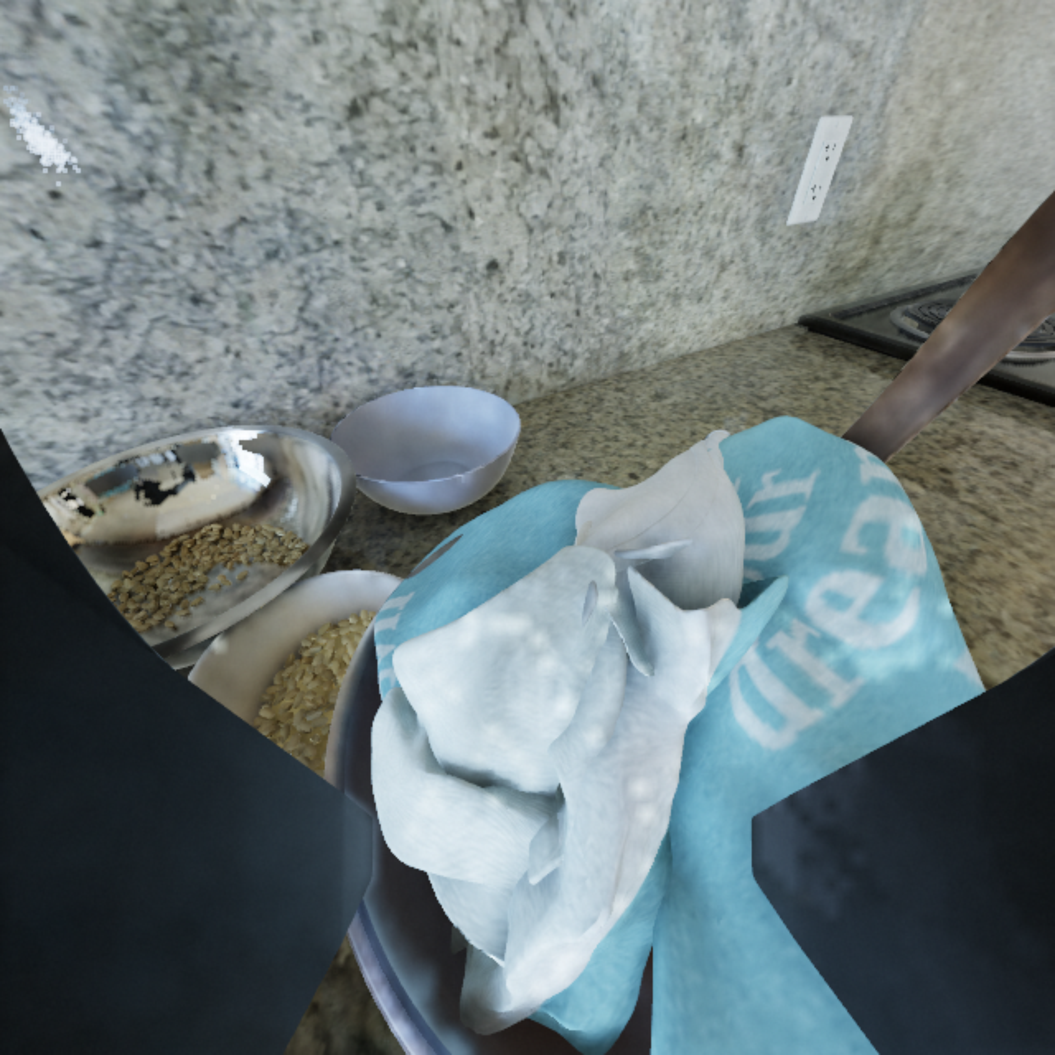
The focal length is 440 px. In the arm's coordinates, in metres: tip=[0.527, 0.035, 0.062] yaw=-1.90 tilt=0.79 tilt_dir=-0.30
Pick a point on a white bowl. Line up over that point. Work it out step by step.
White bowl: at (465, 455)
Where the gripper would land: (559, 861)
Offset right in the image ≈ -0.077 m
Offset up in the image ≈ 0.369 m
Image right, in the arm's axes = (cos(yaw), sin(yaw)) = (cos(-1.90), sin(-1.90)) = (-0.323, -0.946)
Image up, in the arm's axes = (-sin(yaw), cos(yaw)) = (0.946, -0.323)
Move = offset right · image right + offset up · image up = -0.077 · (-0.323, -0.946) + 0.369 · (0.946, -0.323) = (0.374, -0.046) m
Goal = tip + move = (0.527, 0.035) + (0.374, -0.046) = (0.901, -0.011) m
Distance to move = √(0.374² + (-0.046)²) = 0.377 m
Lined up before the move (within 0.02 m)? 0.377 ≥ 0.02, so no
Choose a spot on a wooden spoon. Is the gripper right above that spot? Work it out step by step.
Wooden spoon: at (1026, 267)
Where the gripper would land: (559, 861)
Offset right in the image ≈ 0.153 m
Offset up in the image ≈ 0.139 m
Image right, in the arm's axes = (cos(yaw), sin(yaw)) = (cos(-1.90), sin(-1.90)) = (-0.323, -0.946)
Image up, in the arm's axes = (-sin(yaw), cos(yaw)) = (0.946, -0.323)
Move = offset right · image right + offset up · image up = 0.153 · (-0.323, -0.946) + 0.139 · (0.946, -0.323) = (0.082, -0.190) m
Goal = tip + move = (0.527, 0.035) + (0.082, -0.190) = (0.609, -0.155) m
Distance to move = √(0.082² + (-0.190)²) = 0.207 m
Lined up (within 0.02 m)? 0.207 ≥ 0.02, so no
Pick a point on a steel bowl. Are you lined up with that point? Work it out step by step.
Steel bowl: at (122, 493)
Where the gripper would land: (559, 861)
Offset right in the image ≈ -0.339 m
Offset up in the image ≈ 0.257 m
Image right, in the arm's axes = (cos(yaw), sin(yaw)) = (cos(-1.90), sin(-1.90)) = (-0.323, -0.946)
Image up, in the arm's axes = (-sin(yaw), cos(yaw)) = (0.946, -0.323)
Move = offset right · image right + offset up · image up = -0.339 · (-0.323, -0.946) + 0.257 · (0.946, -0.323) = (0.353, 0.238) m
Goal = tip + move = (0.527, 0.035) + (0.353, 0.238) = (0.880, 0.273) m
Distance to move = √(0.353² + 0.238²) = 0.426 m
Lined up (within 0.02 m)? 0.426 ≥ 0.02, so no
